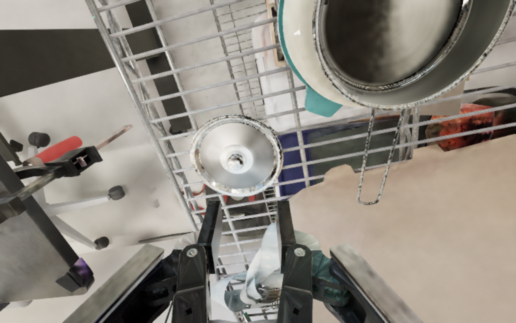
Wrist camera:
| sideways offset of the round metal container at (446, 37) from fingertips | right by 121 millimetres |
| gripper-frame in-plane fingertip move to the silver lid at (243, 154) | left by 9 millimetres, down by 11 millimetres |
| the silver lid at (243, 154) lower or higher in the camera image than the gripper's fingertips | higher |
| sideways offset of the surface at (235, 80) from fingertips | left by 15 millimetres |
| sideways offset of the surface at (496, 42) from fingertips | right by 129 millimetres |
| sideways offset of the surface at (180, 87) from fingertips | left by 69 millimetres |
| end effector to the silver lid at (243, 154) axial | 106 millimetres |
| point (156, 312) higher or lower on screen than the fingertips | lower |
